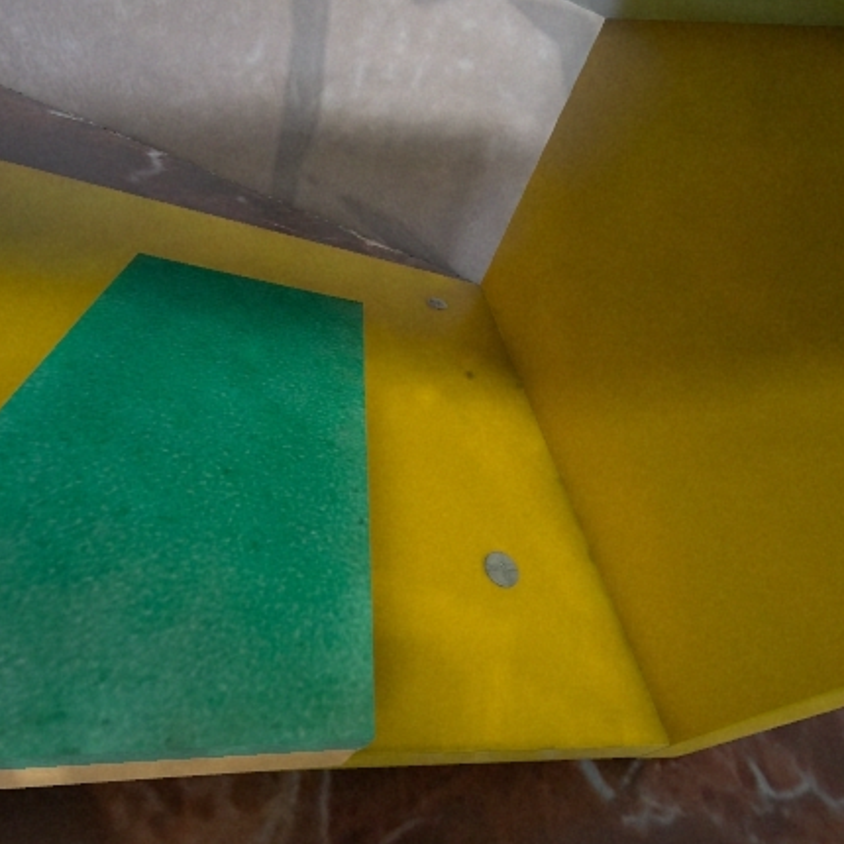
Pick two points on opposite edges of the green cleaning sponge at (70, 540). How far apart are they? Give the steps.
Real size ≈ 7.9 cm
Edges: (64, 333), (77, 782)
Size in pixels = √((77 − 64)² + (782 − 333)²) = 449 px
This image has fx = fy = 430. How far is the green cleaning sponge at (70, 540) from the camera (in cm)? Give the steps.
Distance from the camera = focal length × real size ÷ size in pixels = 430 × 7.9 ÷ 449 = 7.6 cm
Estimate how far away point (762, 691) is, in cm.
7.7
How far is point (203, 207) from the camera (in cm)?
23.9
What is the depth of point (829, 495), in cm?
7.3
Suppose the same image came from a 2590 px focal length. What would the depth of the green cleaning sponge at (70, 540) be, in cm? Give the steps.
Distance from the camera = focal length × real size ÷ size in pixels = 2590 × 7.9 ÷ 449 = 45.6 cm
